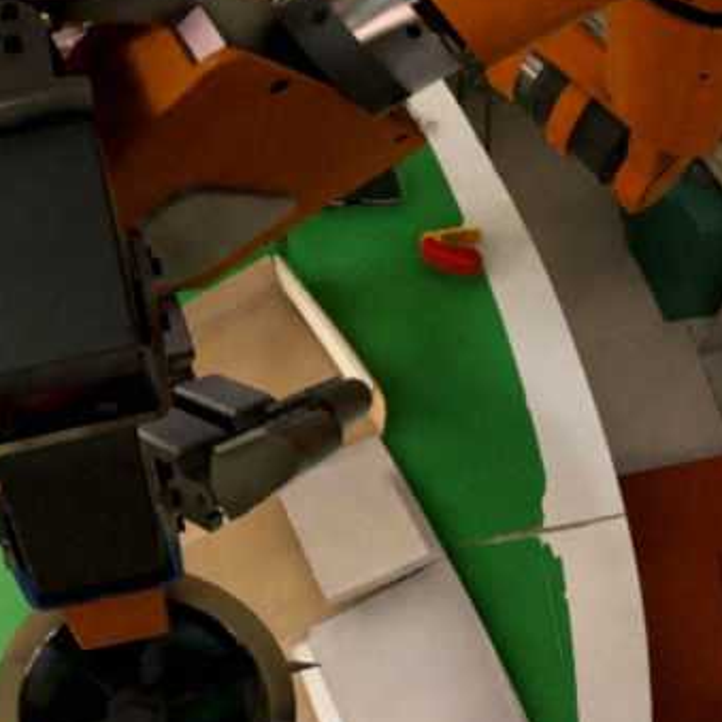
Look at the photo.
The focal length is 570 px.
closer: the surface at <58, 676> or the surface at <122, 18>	The surface at <122, 18>.
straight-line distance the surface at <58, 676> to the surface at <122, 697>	2 cm.
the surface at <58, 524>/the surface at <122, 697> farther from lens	The surface at <122, 697>.
